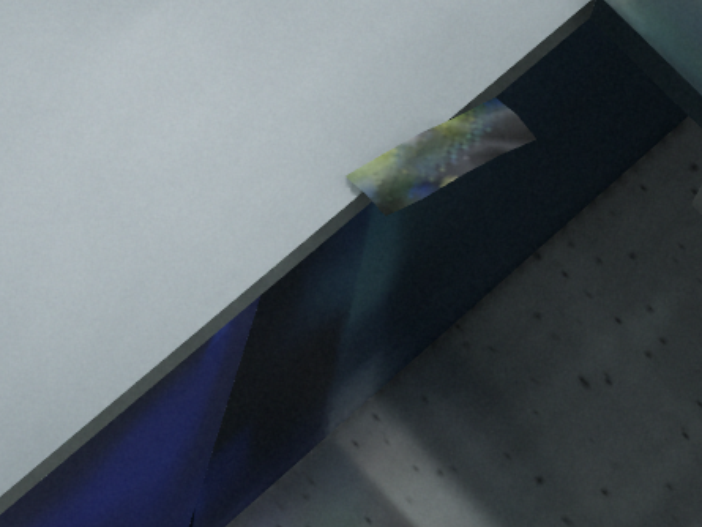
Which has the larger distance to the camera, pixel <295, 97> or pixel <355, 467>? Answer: Pixel <355, 467>.
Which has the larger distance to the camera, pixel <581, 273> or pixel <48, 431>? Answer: Pixel <581, 273>.
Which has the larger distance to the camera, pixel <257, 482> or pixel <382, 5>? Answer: Pixel <257, 482>.
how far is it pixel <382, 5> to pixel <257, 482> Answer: Approx. 0.58 m.
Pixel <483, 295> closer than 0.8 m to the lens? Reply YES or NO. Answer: NO.
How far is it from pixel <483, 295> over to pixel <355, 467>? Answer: Approx. 0.16 m.
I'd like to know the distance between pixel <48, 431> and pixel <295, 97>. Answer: Approx. 0.21 m.
